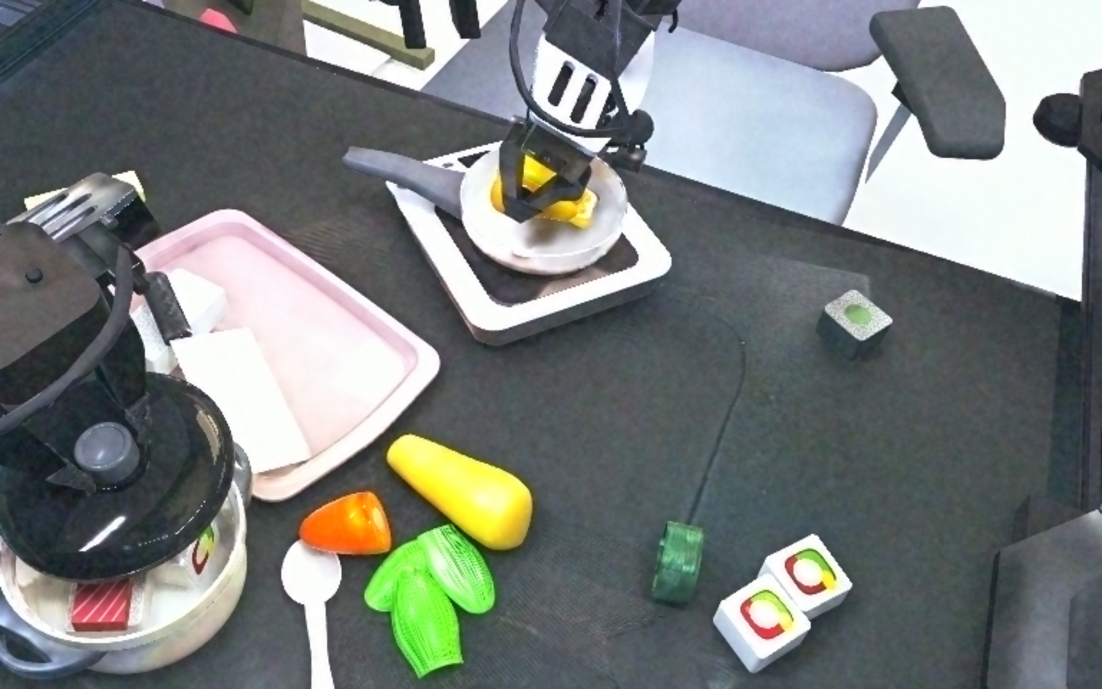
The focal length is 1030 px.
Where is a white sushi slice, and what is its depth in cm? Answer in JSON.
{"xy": [766, 612], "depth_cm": 55.1}
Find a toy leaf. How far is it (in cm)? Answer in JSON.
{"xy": [432, 646], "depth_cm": 53.6}
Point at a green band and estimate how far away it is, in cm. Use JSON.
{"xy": [680, 567], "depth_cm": 54.9}
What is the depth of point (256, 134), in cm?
80.0
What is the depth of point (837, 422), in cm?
66.7
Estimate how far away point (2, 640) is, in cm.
48.3
